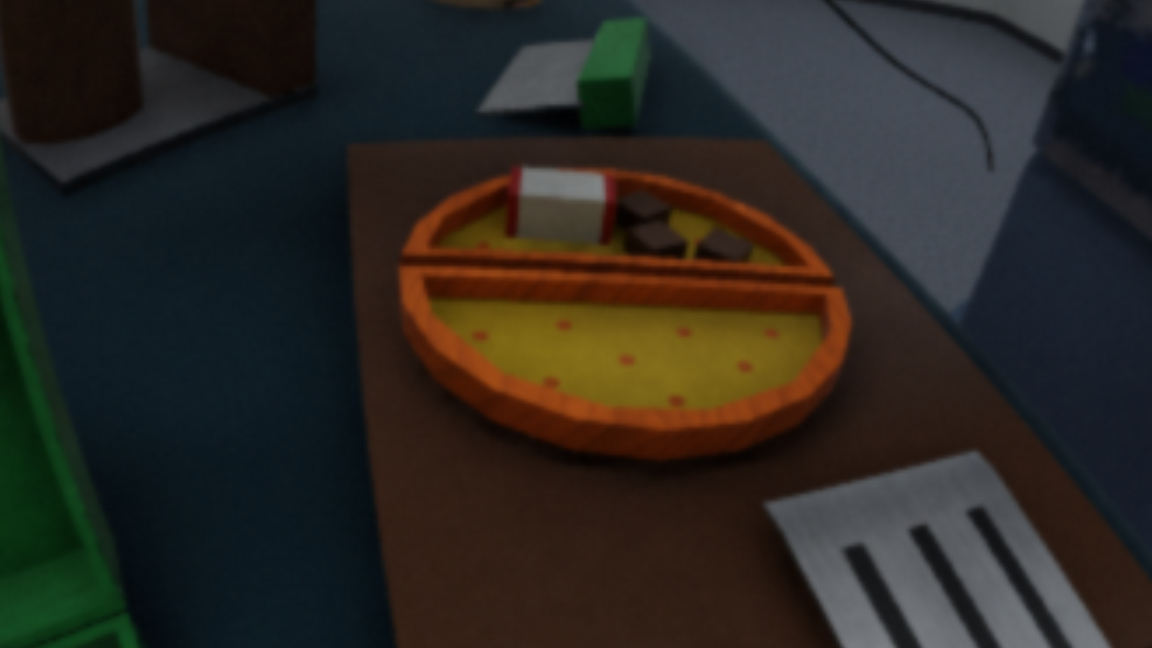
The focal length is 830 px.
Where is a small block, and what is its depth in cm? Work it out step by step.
Pixel: (590, 218)
Edge pixels: (507, 201), (616, 210)
Size in pixels = sqrt((616 - 507)**2 + (210 - 201)**2) = 109 px
True size ~ 2.8 cm
Distance = focal length * true size / size in pixels = 830 * 2.8 / 109 = 21.3 cm
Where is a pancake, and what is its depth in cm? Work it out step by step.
Pixel: (761, 348)
Edge pixels: (399, 285), (846, 341)
Size in pixels = sqrt((846 - 399)**2 + (341 - 285)**2) = 450 px
True size ~ 10.3 cm
Distance = focal length * true size / size in pixels = 830 * 10.3 / 450 = 19.0 cm
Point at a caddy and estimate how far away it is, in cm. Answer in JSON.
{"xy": [229, 33], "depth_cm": 29.3}
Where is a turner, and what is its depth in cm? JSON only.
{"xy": [919, 569], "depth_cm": 14.7}
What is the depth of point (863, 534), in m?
0.150
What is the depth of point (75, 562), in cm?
12.6
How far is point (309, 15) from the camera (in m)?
0.293
